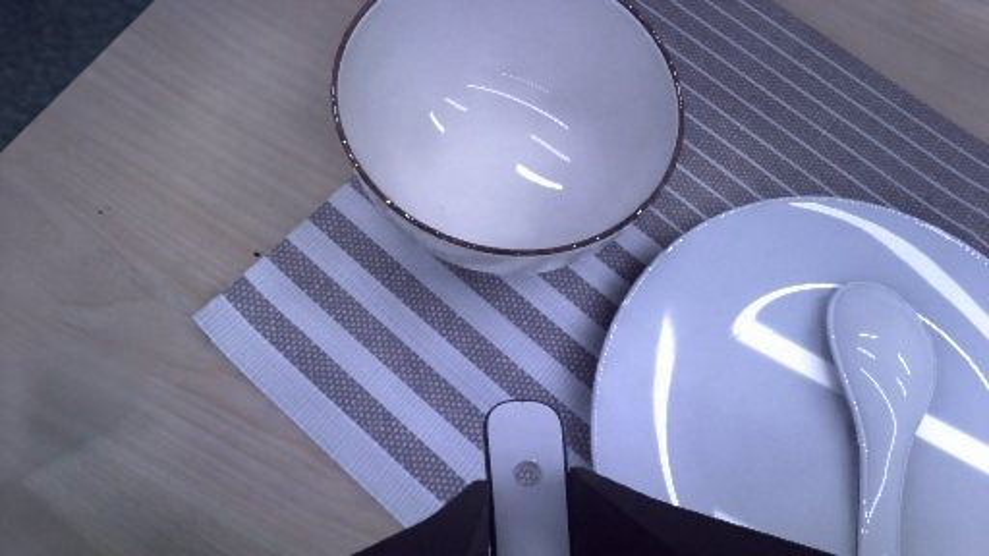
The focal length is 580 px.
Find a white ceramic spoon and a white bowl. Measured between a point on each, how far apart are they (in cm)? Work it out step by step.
White ceramic spoon: at (899, 396), depth: about 20.8 cm
White bowl: at (592, 132), depth: about 24.3 cm
Difference in the image plane: about 14.6 cm
Depth difference = 24.3 - 20.8 = 3.5 cm
Total distance = sqrt(difference in the image plane^2 + depth difference^2) = sqrt(14.6^2 + 3.5^2) = 15.0 cm
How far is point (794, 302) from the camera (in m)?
0.236
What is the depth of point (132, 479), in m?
0.206
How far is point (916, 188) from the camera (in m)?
0.270
